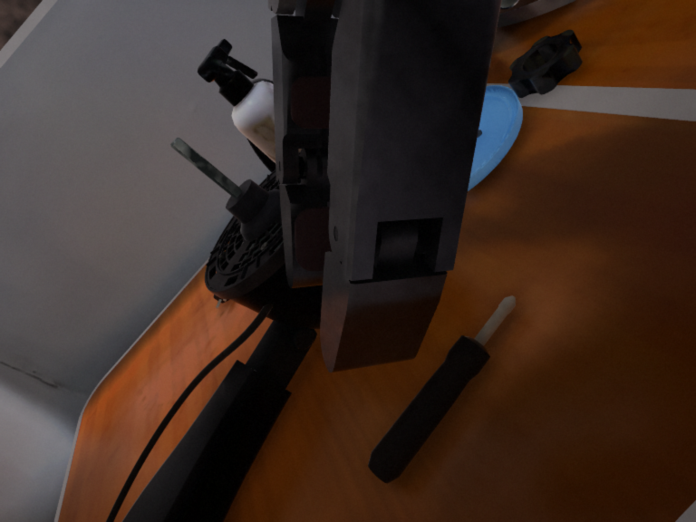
In this photo, of the black handled screwdriver at (387, 456) and the black knob nut at (526, 71), the one closer to the camera is the black handled screwdriver.
In this image, the depth of pixel (362, 168) is roughly 12.5 cm.
Measured from the camera, the farther of pixel (457, 176) and pixel (149, 507) is pixel (149, 507).
The segment joining pixel (457, 176) and the black handled screwdriver at (387, 456) has a length of 15.1 cm.
Of the two, pixel (500, 310) and pixel (419, 147), the one nearest the camera is pixel (419, 147).
The distance between the lens and pixel (342, 28) is 12.6 cm.
